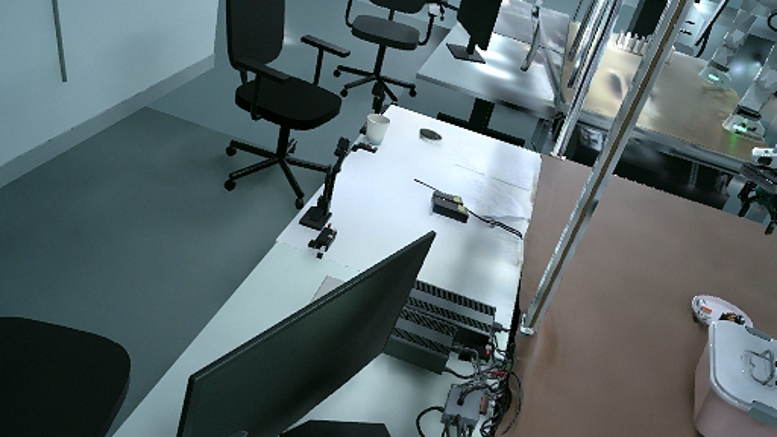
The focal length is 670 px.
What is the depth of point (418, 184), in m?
2.368
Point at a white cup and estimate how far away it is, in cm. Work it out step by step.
Pixel: (378, 131)
Opposite edges: (376, 145), (379, 114)
Apparent size = sqrt((379 - 376)**2 + (145 - 114)**2) = 31 px
Physical size ~ 12.5 cm
Distance = focal length * physical size / apparent size = 670 * 12.5 / 31 = 270.2 cm
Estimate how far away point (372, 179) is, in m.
2.320
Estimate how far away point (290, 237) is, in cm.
192.2
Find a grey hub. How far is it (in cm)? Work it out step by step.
Pixel: (468, 408)
Opposite edges: (444, 403), (486, 411)
Apparent size = sqrt((486 - 444)**2 + (411 - 403)**2) = 43 px
Physical size ~ 9.4 cm
Distance = focal length * physical size / apparent size = 670 * 9.4 / 43 = 146.5 cm
